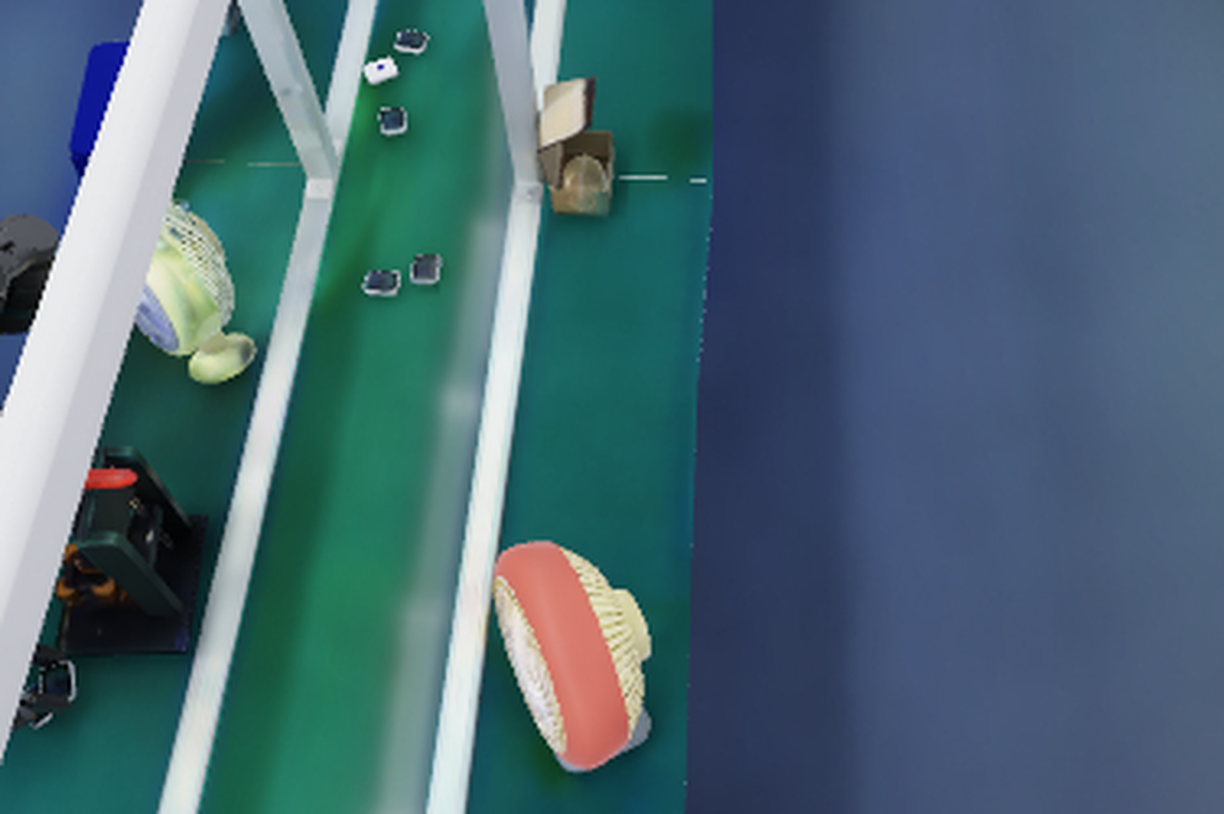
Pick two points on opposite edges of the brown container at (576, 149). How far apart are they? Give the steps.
Real size: about 18.5 cm
Edges: (576, 81), (576, 214)
Size in pixels = 214 - 81 = 133 px
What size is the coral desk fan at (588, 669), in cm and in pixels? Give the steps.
Real size: about 23.3 cm
Edges: (538, 544), (621, 751)
Size in pixels = sqrt((621 - 538)^2 + (751 - 544)^2) = 223 px
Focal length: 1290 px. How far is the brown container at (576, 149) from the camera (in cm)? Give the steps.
Depth = focal length * real size / size in pixels = 1290 * 18.5 / 133 = 179.4 cm
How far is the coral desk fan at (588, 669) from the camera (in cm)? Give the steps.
Depth = focal length * real size / size in pixels = 1290 * 23.3 / 223 = 134.8 cm
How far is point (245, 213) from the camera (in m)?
1.878
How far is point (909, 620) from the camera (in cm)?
234.4
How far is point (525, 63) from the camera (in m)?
1.686
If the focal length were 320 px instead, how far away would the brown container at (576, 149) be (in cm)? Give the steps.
Depth = focal length * real size / size in pixels = 320 * 18.5 / 133 = 44.5 cm
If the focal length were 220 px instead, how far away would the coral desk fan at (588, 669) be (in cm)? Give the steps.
Depth = focal length * real size / size in pixels = 220 * 23.3 / 223 = 23.0 cm
